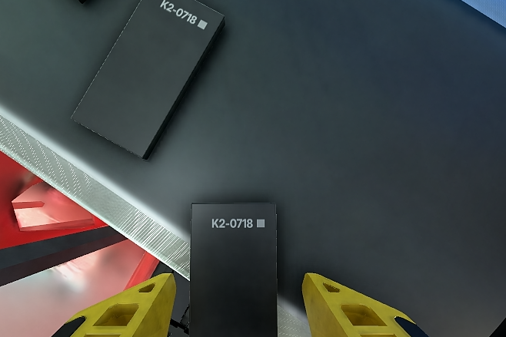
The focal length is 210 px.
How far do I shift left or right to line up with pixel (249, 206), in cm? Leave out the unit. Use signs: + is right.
0.5

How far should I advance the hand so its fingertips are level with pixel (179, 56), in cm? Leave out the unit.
6.9

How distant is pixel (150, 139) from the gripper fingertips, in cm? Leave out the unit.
8.5

